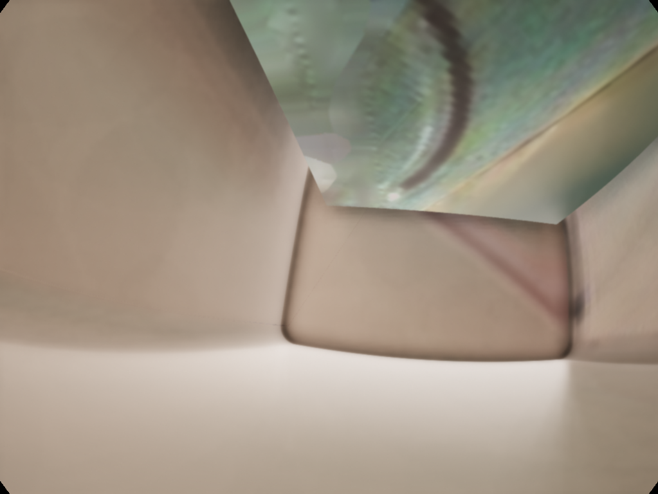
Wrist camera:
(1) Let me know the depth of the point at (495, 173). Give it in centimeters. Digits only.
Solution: 9.6
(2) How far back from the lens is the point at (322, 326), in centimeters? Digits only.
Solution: 15.1
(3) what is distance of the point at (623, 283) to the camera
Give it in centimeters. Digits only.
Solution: 7.8
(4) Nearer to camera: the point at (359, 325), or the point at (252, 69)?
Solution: point at (252, 69)
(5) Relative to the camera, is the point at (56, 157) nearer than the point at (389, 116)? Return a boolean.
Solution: True
